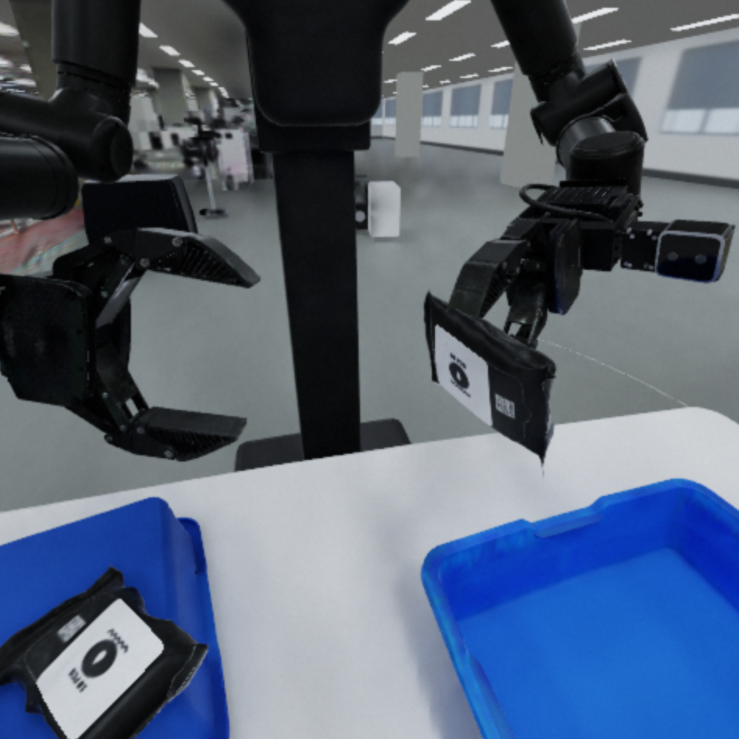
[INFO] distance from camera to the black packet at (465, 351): 26.9 cm
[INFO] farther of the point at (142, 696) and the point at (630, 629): the point at (630, 629)
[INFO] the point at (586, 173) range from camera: 43.5 cm
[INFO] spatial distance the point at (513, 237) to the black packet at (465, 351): 10.8 cm
